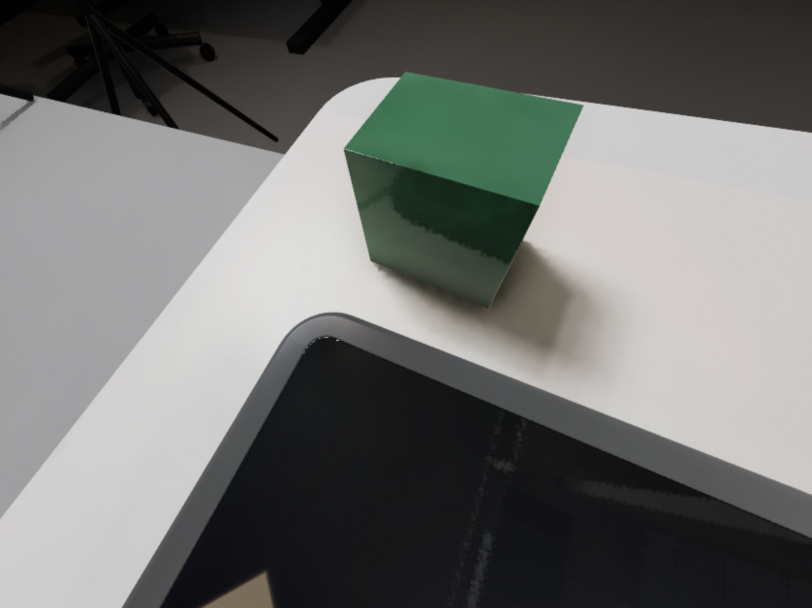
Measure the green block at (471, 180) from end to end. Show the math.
Real size ≈ 3.6 cm
Opposite edges: (357, 131), (537, 209)
Size in the image = √((537 - 357)² + (209 - 131)²) = 196 px
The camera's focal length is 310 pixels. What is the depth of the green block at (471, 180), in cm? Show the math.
Distance from the camera = focal length × real size / size in the image = 310 × 3.6 / 196 = 5.7 cm
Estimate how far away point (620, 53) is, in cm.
99.7
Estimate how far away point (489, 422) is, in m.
0.066
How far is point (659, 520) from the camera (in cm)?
5.6
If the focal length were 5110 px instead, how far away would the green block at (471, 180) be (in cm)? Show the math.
Distance from the camera = focal length × real size / size in the image = 5110 × 3.6 / 196 = 93.9 cm
